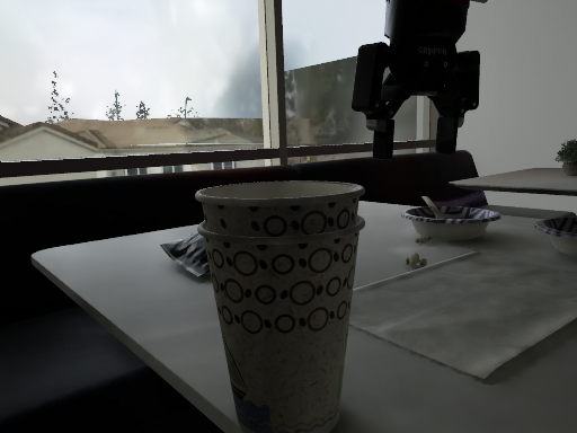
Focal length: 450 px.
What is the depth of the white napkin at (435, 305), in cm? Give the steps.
Actual size ≈ 17.8 cm
Edge pixels: (356, 288), (556, 331)
Size in the image = √((556 − 356)² + (331 − 288)²) = 205 px
Depth = focal length × actual size ÷ size in the image = 450 × 17.8 ÷ 205 = 39.1 cm
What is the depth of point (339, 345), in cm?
23.1
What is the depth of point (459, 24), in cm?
39.7
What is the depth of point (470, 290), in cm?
45.1
